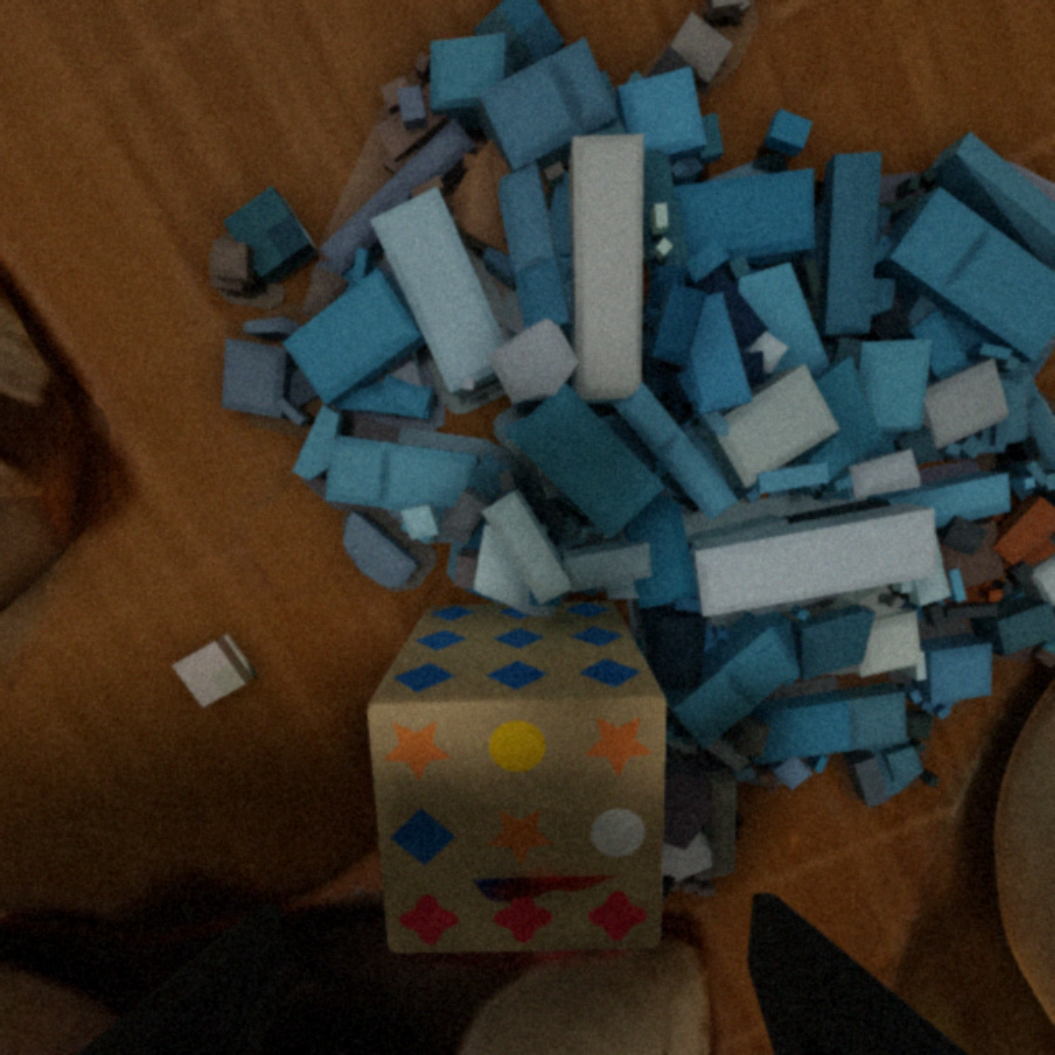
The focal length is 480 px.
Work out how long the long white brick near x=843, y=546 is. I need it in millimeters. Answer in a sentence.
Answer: Based on the photo, the length of the long white brick near x=843, y=546 is estimated at 59 mm.
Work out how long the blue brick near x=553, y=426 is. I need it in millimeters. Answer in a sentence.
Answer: Based on the photo, the length of the blue brick near x=553, y=426 is estimated at 33 mm.
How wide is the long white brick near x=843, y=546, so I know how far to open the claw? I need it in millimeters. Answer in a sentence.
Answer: To grasp the long white brick near x=843, y=546, the gripper must open about 19 mm.
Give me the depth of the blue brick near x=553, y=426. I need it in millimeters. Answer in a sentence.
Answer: The distance from the camera to the blue brick near x=553, y=426 is 106 mm.
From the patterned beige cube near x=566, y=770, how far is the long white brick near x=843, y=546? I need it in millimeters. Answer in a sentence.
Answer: The patterned beige cube near x=566, y=770 and the long white brick near x=843, y=546 are 86 mm apart.
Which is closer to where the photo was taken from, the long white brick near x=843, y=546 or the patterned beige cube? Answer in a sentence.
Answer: Between the long white brick near x=843, y=546 and the patterned beige cube, the lens is nearest to the patterned beige cube.
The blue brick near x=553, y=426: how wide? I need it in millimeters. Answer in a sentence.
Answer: In reality, the blue brick near x=553, y=426 is 17 mm wide.
